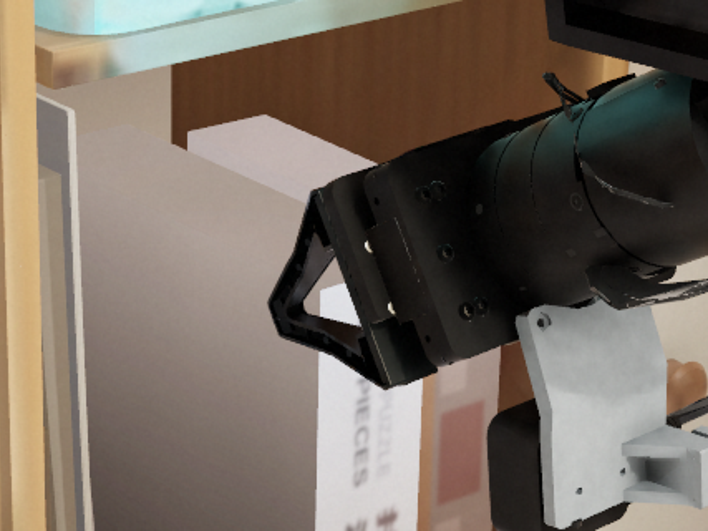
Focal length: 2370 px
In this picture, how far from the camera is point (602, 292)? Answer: 69.6 centimetres
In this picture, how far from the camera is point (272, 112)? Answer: 100.7 centimetres
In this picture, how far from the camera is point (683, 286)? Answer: 68.6 centimetres
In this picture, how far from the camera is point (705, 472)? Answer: 74.0 centimetres
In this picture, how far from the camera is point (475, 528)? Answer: 91.5 centimetres
